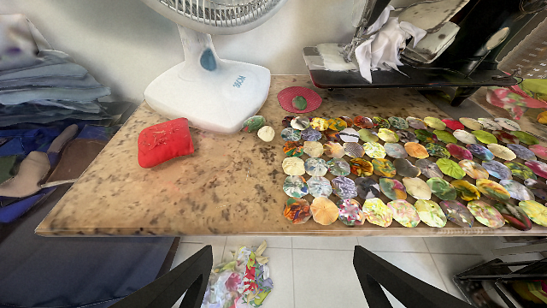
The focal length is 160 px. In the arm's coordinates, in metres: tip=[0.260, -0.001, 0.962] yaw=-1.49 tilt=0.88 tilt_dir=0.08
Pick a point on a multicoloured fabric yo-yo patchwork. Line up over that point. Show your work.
Multicoloured fabric yo-yo patchwork: pixel (502, 207)
Where the gripper would land: (275, 277)
Offset right in the picture ≈ 0.298 m
Offset up in the picture ≈ 0.061 m
Picture right, in the arm's axes = (cos(yaw), sin(yaw)) = (cos(-1.49), sin(-1.49)) = (0.081, -0.997)
Picture up, in the arm's axes = (-sin(yaw), cos(yaw)) = (0.997, 0.081)
Move = offset right * picture right + offset up * picture up = 0.298 * (0.081, -0.997) + 0.061 * (0.997, 0.081) = (0.085, -0.292) m
Target = tip + move = (0.260, -0.001) + (0.085, -0.292) = (0.345, -0.293) m
Distance to move = sqrt(0.085^2 + (-0.292)^2) = 0.304 m
Lined up already (within 0.02 m)? 0.304 >= 0.02, so no
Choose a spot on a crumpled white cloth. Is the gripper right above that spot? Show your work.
Crumpled white cloth: pixel (384, 47)
Where the gripper would land: (275, 277)
Offset right in the picture ≈ 0.199 m
Offset up in the picture ≈ 0.323 m
Picture right, in the arm's axes = (cos(yaw), sin(yaw)) = (cos(-1.49), sin(-1.49)) = (0.081, -0.997)
Picture up, in the arm's axes = (-sin(yaw), cos(yaw)) = (0.997, 0.081)
Move = offset right * picture right + offset up * picture up = 0.199 * (0.081, -0.997) + 0.323 * (0.997, 0.081) = (0.338, -0.172) m
Target = tip + move = (0.260, -0.001) + (0.338, -0.172) = (0.598, -0.173) m
Distance to move = sqrt(0.338^2 + (-0.172)^2) = 0.379 m
Lined up (within 0.02 m)? 0.379 >= 0.02, so no
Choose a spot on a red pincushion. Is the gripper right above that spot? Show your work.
Red pincushion: pixel (176, 139)
Where the gripper would land: (275, 277)
Offset right in the picture ≈ -0.165 m
Offset up in the picture ≈ 0.169 m
Picture right, in the arm's axes = (cos(yaw), sin(yaw)) = (cos(-1.49), sin(-1.49)) = (0.081, -0.997)
Picture up, in the arm's axes = (-sin(yaw), cos(yaw)) = (0.997, 0.081)
Move = offset right * picture right + offset up * picture up = -0.165 * (0.081, -0.997) + 0.169 * (0.997, 0.081) = (0.155, 0.178) m
Target = tip + move = (0.260, -0.001) + (0.155, 0.178) = (0.415, 0.177) m
Distance to move = sqrt(0.155^2 + 0.178^2) = 0.236 m
Lined up (within 0.02 m)? 0.236 >= 0.02, so no
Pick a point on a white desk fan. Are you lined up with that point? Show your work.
White desk fan: pixel (214, 83)
Where the gripper would land: (275, 277)
Offset right in the picture ≈ -0.122 m
Offset up in the picture ≈ 0.298 m
Picture right, in the arm's axes = (cos(yaw), sin(yaw)) = (cos(-1.49), sin(-1.49)) = (0.081, -0.997)
Picture up, in the arm's axes = (-sin(yaw), cos(yaw)) = (0.997, 0.081)
Move = offset right * picture right + offset up * picture up = -0.122 * (0.081, -0.997) + 0.298 * (0.997, 0.081) = (0.287, 0.146) m
Target = tip + move = (0.260, -0.001) + (0.287, 0.146) = (0.547, 0.145) m
Distance to move = sqrt(0.287^2 + 0.146^2) = 0.322 m
Lined up (within 0.02 m)? 0.322 >= 0.02, so no
